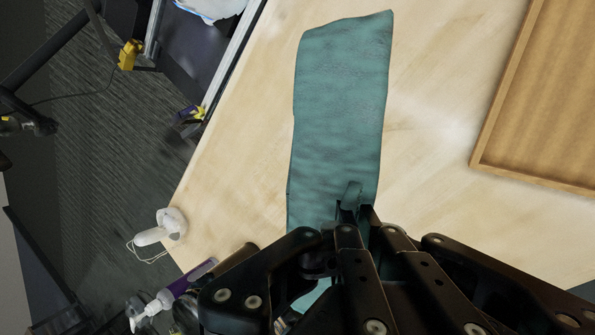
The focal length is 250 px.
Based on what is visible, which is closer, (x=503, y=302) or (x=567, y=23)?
(x=503, y=302)

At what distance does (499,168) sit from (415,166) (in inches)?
3.80

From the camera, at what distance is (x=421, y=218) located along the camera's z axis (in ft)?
1.26

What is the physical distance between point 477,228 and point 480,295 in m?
0.31

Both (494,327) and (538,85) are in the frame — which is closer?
(494,327)

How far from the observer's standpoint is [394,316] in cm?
7.5

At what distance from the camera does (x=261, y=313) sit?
0.07 metres

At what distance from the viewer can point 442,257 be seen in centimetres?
10.7

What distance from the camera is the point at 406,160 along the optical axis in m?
0.37

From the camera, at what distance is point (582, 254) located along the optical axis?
300 mm

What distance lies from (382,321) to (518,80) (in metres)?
0.35

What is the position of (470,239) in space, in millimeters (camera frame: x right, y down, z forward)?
(243, 102, 357)

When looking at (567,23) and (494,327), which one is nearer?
(494,327)

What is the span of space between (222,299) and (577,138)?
38.6cm

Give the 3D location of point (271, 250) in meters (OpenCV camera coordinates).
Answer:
(-0.010, 0.033, 0.101)

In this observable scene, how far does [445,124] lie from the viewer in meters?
0.34

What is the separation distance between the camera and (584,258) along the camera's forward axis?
0.985 feet
